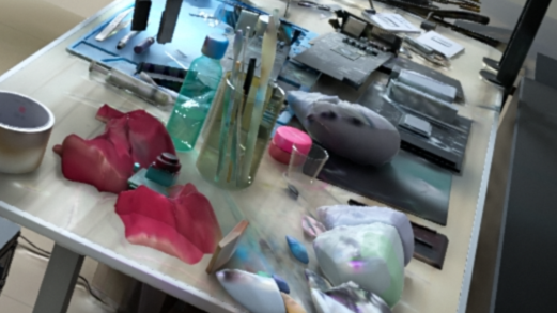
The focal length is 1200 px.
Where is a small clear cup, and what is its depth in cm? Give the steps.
Location: (307, 165)
Edges: (289, 160), (321, 166)
Size in pixels = sqrt((321 - 289)^2 + (166 - 160)^2) = 33 px
Real size: about 3.9 cm
Depth = focal length * real size / size in pixels = 1200 * 3.9 / 33 = 141.8 cm
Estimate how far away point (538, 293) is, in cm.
144.2
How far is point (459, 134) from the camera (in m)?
1.740
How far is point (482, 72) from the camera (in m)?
2.037
